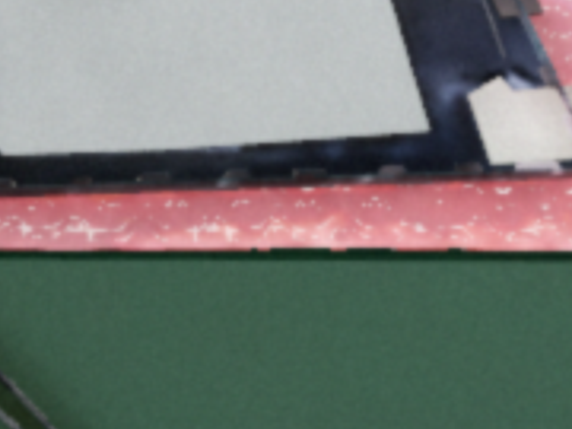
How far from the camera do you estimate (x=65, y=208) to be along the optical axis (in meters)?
0.176

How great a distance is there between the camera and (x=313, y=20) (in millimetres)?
220

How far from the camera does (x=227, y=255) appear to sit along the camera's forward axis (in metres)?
0.182

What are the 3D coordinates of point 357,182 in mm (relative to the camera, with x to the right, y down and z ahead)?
(17, -10, 192)

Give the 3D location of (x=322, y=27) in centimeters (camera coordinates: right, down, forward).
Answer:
(1.0, -6.2, 21.9)

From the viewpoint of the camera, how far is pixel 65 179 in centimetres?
17.4

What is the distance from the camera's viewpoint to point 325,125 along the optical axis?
200mm

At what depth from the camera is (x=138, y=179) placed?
0.179 m

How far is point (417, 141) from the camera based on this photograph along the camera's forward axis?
7.98 inches

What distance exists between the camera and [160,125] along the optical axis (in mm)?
189

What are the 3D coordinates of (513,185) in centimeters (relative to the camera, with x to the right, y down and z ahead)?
(6.0, -0.9, 20.6)

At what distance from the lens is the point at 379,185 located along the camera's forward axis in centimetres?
19.8
